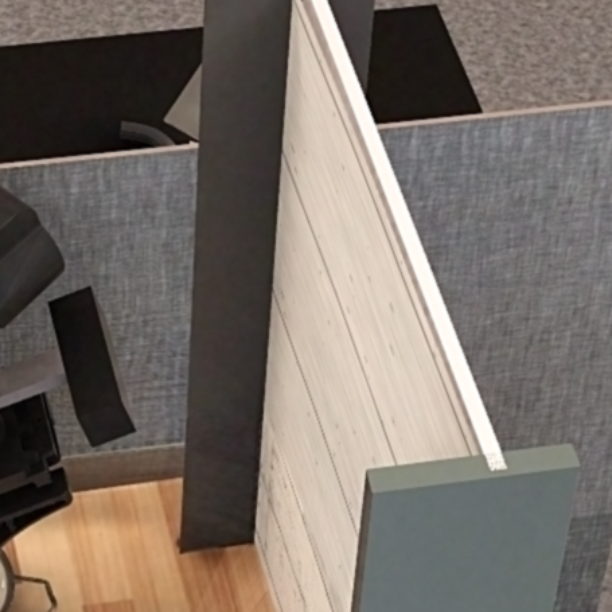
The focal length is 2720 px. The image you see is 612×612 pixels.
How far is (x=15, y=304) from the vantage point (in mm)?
1408

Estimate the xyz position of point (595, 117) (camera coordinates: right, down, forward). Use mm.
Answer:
(164, -106, 1551)

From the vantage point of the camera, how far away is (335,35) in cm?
130.0

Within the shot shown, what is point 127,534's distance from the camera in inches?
63.33

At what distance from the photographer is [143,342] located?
1.590 metres

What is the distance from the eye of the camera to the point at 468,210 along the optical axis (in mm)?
1578

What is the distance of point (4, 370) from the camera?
1438mm

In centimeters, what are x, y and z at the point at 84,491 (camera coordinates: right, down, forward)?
(-13.4, 11.2, 163.2)

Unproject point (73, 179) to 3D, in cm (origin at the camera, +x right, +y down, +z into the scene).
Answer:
(-12.8, -6.9, 149.3)

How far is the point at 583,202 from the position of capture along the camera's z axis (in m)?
1.595

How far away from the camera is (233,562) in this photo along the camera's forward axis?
159.7 centimetres

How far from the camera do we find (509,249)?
1.607 metres
